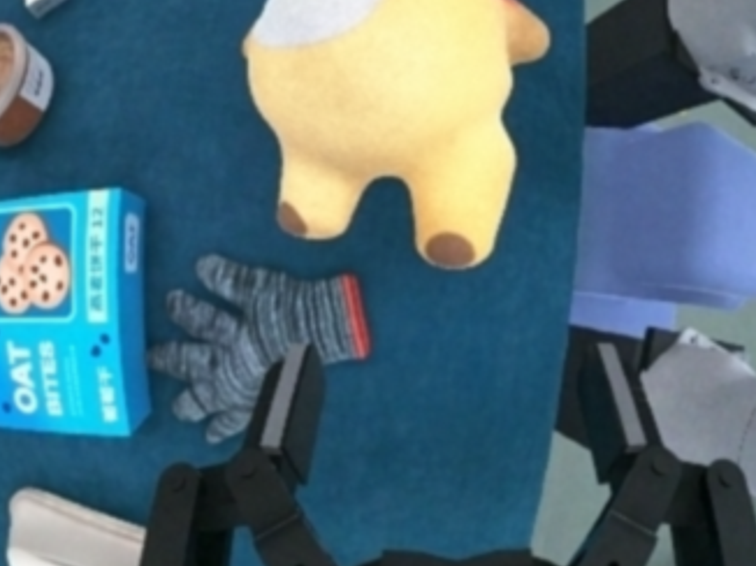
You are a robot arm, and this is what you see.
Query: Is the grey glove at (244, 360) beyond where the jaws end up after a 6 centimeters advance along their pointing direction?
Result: Yep.
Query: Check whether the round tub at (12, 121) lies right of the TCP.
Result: Nope.
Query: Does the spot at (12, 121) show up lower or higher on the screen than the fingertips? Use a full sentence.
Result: The spot at (12, 121) is higher in the frame.
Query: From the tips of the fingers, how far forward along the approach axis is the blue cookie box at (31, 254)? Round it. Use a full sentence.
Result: The remaining forward travel before the fingers are even with the blue cookie box at (31, 254) is 8 centimeters.
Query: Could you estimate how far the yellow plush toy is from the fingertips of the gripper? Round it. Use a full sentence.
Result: Right now, the yellow plush toy is 10 centimeters from the gripper tips.
